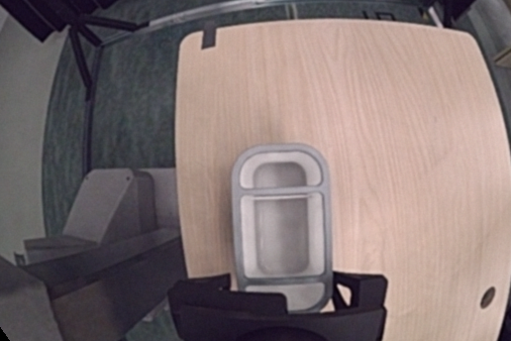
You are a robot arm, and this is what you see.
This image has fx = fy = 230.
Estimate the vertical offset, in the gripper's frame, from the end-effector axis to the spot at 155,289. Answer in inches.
The up/down move of the end effector in its own frame that lines it up with the spot at 155,289 is 5.6 in down.
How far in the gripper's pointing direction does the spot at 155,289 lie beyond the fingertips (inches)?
6.4 in or so.
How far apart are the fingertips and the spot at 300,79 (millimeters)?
The spot at 300,79 is 252 mm away.
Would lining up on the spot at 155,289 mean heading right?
no
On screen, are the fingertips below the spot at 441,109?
Yes.
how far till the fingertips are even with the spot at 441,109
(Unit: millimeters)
107 mm ahead.
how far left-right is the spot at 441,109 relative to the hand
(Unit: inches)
Roughly 10.5 in to the right for the spot at 441,109.
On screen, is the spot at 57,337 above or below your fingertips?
In the picture, the spot at 57,337 is below the fingertips.
